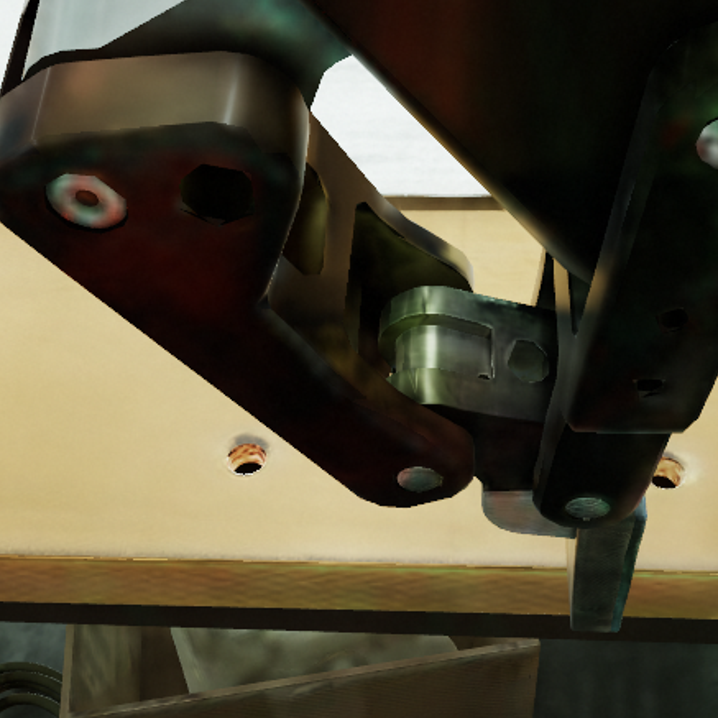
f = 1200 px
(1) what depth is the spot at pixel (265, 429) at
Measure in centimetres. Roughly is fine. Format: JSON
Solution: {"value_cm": 24}
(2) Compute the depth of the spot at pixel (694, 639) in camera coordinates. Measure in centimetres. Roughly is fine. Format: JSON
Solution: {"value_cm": 29}
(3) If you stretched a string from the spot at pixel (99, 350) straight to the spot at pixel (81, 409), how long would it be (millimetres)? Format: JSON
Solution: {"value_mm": 17}
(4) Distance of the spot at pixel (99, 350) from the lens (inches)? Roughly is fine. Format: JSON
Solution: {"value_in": 10}
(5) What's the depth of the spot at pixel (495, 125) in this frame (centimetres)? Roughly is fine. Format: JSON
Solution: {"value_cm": 9}
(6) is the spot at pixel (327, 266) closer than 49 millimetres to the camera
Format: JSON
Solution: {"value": false}
